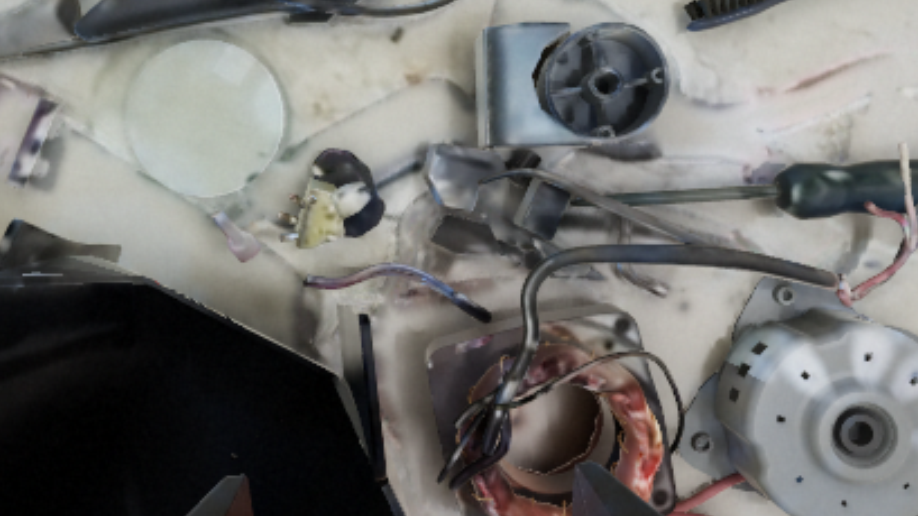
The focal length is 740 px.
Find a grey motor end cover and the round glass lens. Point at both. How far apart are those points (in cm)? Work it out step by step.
Grey motor end cover: pixel (907, 447), depth ≈ 25.0 cm
Round glass lens: pixel (203, 126), depth ≈ 27.9 cm
Difference in the image plane ≈ 26.8 cm
Depth difference = 27.9 − 25.0 = 2.9 cm
Total distance = √(difference in the image plane² + depth difference²) = √(26.8² + 2.9²) = 27.0 cm
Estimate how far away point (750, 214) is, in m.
0.28
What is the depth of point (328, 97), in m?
0.28
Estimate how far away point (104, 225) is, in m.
0.29
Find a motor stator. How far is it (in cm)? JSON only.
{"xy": [456, 366], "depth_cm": 25.6}
